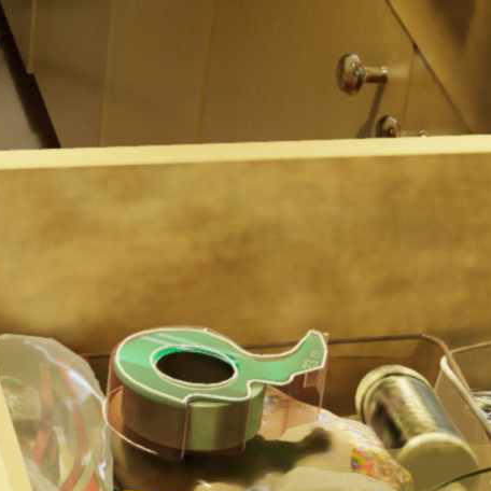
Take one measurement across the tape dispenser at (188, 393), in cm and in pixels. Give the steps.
Real size ≈ 8.0 cm
Edge pixels: (106, 391), (322, 397)
Apparent size = √((322 − 106)² + (397 − 391)²) = 216 px
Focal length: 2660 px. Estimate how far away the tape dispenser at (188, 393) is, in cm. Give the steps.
Distance = focal length × real size / apparent size = 2660 × 8.0 / 216 = 98.5 cm
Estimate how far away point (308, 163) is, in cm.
99.5
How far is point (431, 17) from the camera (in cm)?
145.8
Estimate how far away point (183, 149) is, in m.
0.99
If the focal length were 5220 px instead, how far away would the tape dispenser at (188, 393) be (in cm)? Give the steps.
Distance = focal length × real size / apparent size = 5220 × 8.0 / 216 = 193.3 cm
